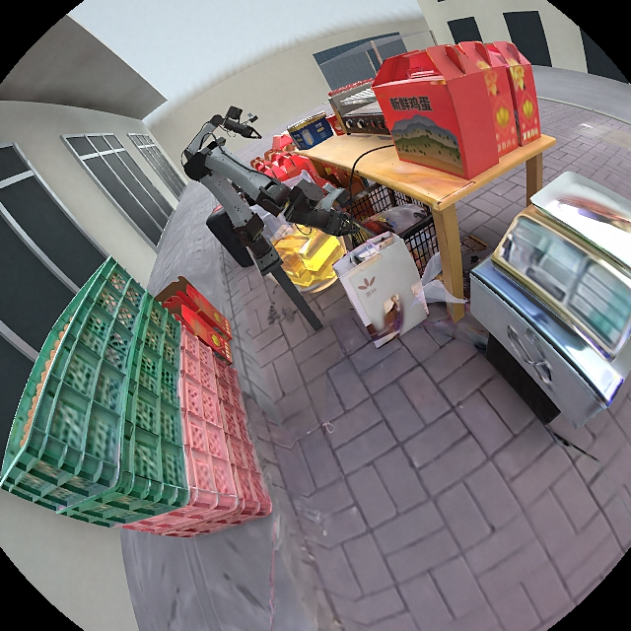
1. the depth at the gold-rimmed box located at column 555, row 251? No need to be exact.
About 34 centimetres from the camera.
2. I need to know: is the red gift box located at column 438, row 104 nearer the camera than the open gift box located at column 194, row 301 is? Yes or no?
yes
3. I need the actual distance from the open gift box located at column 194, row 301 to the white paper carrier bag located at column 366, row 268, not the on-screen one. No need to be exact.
Close to 77 centimetres.
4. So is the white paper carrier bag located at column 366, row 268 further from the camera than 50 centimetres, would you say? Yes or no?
yes
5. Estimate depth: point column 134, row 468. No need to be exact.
That's 37 centimetres.
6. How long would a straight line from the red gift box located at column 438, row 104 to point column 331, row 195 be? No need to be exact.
I get 37 centimetres.
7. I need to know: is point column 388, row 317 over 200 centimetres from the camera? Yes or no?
no
